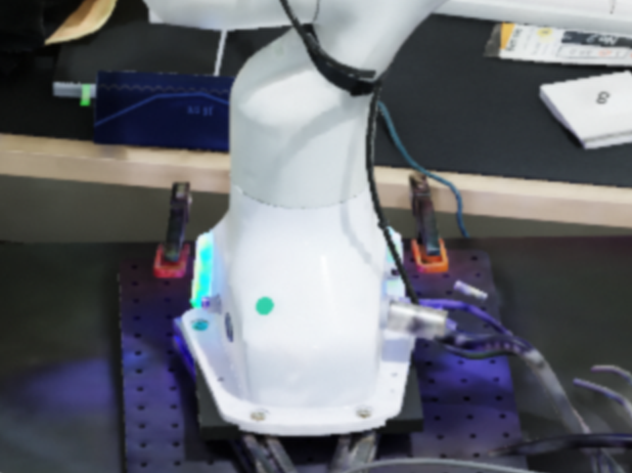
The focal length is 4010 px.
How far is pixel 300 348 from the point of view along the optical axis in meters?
3.036

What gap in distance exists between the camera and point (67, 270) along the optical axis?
331.5 centimetres

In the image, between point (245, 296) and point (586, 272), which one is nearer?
point (245, 296)

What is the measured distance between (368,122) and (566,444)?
29.7 centimetres

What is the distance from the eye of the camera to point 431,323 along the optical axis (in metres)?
3.084

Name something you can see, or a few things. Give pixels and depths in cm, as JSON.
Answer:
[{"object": "white box", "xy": [597, 114], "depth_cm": 344.7}, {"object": "dark navy case", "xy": [122, 122], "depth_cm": 341.8}]

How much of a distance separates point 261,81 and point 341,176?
96 mm

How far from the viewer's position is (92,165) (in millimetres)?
3417

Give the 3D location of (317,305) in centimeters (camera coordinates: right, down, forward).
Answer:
(0.1, 5.3, 304.6)

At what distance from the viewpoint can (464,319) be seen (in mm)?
3236

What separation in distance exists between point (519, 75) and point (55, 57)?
40.9 centimetres

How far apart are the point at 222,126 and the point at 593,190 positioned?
0.320 metres

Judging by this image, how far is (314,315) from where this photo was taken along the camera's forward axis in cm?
304.3

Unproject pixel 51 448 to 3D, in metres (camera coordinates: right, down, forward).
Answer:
(-0.204, 0.164, 3.101)

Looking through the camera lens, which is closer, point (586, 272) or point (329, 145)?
point (329, 145)

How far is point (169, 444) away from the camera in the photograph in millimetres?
3085

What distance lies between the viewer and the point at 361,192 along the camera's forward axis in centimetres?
307.5
